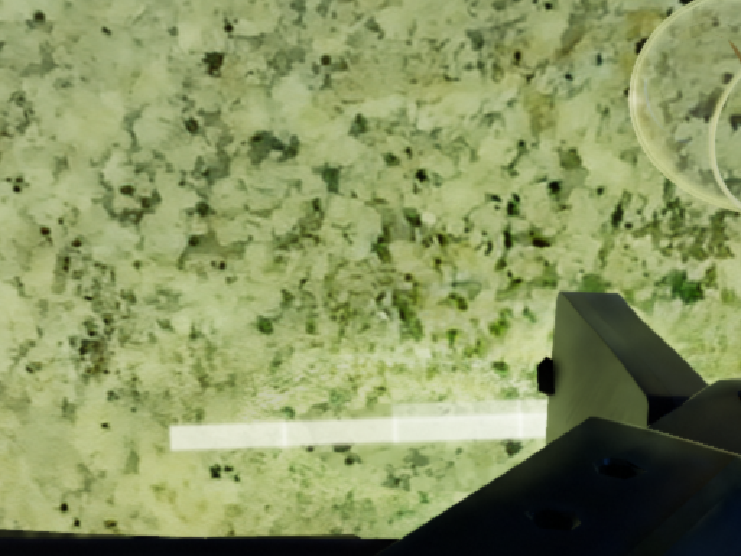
Euclidean distance, fingertips → the point at x=410, y=496? I need it in mm. Answer in JSON.
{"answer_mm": 428}
how much to nudge the hand left or right for the point at x=699, y=306
I need it in mm. Answer in JSON. Positive means left.
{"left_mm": -206}
Along the line the hand is pointing, how far ahead of the fingertips does the point at x=699, y=306 lie? I need it in mm. Answer in JSON.
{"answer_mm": 359}
